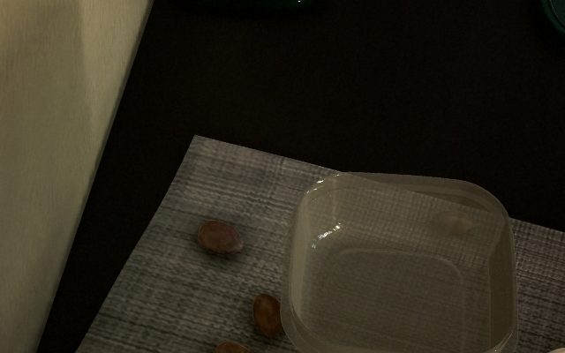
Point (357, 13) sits 620 millimeters from the camera.
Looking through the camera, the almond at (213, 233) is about 509 millimeters away.
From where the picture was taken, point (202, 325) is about 489 millimeters away.
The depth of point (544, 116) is 574 millimeters.
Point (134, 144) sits 556 millimeters from the camera.
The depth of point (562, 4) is 618 millimeters.
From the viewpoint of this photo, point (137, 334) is 485 millimeters away.
